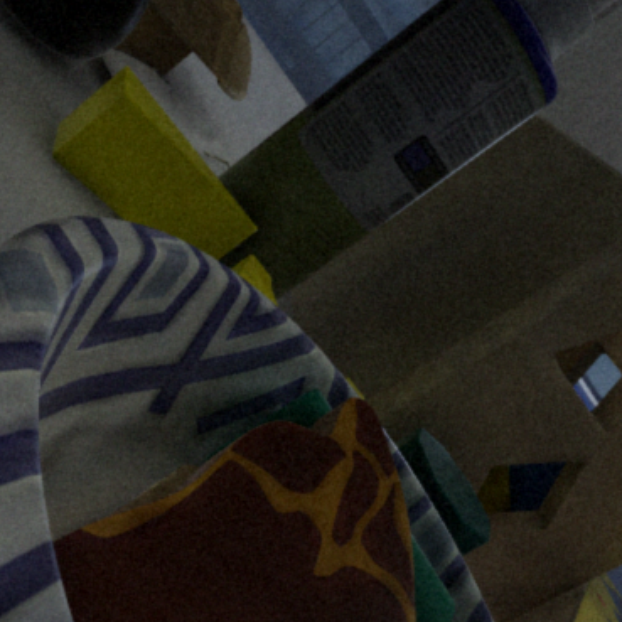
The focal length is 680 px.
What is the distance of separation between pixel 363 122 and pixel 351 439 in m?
0.130

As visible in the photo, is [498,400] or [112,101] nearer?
[112,101]

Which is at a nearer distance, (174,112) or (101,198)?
(101,198)

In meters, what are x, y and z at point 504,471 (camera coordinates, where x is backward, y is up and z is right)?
(-0.273, -0.066, 0.079)

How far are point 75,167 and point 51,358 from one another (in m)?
0.121

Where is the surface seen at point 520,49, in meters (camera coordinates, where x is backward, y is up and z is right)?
(-0.220, 0.083, 0.067)

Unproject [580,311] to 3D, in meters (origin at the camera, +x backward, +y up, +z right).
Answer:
(-0.213, 0.000, 0.086)

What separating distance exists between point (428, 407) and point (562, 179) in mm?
103

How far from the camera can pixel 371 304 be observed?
282 millimetres

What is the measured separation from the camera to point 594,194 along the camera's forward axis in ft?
0.779

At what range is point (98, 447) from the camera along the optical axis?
141 millimetres

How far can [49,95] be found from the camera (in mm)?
236

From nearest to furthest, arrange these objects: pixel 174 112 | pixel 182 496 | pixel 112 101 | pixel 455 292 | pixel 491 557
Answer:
pixel 182 496
pixel 112 101
pixel 455 292
pixel 491 557
pixel 174 112

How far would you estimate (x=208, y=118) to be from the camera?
0.413 m

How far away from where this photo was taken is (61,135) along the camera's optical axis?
21.5cm

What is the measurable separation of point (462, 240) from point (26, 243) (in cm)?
20.3

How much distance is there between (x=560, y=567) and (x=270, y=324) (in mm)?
191

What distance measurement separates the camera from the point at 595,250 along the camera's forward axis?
0.216 meters

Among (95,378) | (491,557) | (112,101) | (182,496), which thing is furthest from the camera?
(491,557)

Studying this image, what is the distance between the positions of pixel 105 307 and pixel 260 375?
5.6 centimetres

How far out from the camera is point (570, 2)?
225 mm

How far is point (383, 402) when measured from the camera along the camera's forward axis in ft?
0.759

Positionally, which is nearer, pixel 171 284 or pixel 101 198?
pixel 171 284
